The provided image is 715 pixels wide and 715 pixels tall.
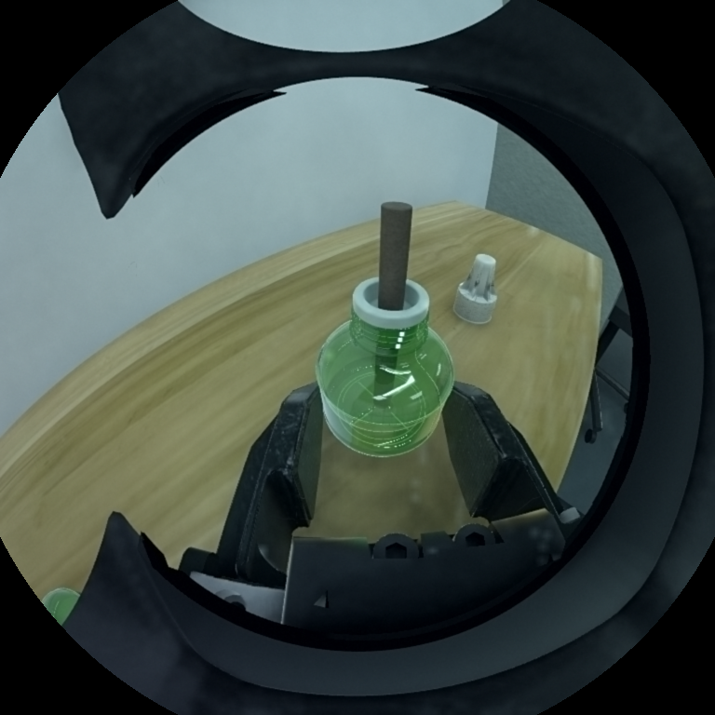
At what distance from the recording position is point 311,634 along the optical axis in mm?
10

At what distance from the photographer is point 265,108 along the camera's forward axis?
166mm

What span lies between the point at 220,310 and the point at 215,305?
10 mm

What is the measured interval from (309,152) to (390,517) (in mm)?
310

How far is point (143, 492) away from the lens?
3.61 inches

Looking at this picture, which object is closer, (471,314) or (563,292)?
(471,314)

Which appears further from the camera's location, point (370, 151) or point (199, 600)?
point (370, 151)

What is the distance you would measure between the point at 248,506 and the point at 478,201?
2.419 feet

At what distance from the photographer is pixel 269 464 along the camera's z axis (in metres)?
0.056

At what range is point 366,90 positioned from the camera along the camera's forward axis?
0.701 feet

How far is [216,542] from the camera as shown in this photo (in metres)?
0.082

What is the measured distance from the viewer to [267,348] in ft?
0.524

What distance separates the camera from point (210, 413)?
126 mm

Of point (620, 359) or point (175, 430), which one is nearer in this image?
point (175, 430)

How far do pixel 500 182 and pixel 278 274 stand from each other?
646 mm

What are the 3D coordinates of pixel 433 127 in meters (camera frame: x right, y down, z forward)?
(0.120, -0.366, 0.319)

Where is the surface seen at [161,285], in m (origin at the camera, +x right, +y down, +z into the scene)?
(-0.174, -0.064, 0.196)

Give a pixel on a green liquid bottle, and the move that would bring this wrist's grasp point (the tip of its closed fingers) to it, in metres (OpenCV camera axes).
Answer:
(386, 385), offset (-0.002, -0.003, -0.035)
